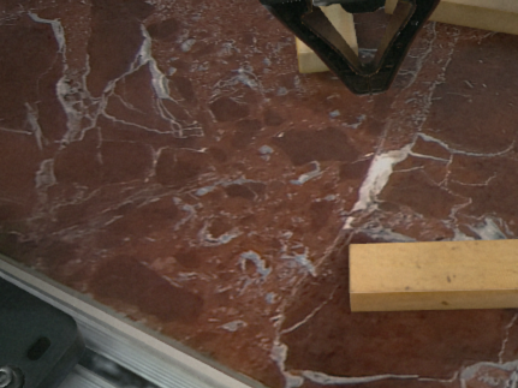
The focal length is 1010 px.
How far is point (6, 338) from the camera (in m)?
0.394
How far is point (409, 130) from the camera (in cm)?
46.6
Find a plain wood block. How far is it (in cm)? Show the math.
Location: (393, 281)
Opposite edges: (444, 241), (445, 309)
Size in pixels = sqrt((445 - 444)**2 + (309 - 241)**2) = 68 px
Real size ~ 2.8 cm
Distance = focal length * real size / size in pixels = 1010 * 2.8 / 68 = 41.6 cm
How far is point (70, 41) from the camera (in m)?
0.518
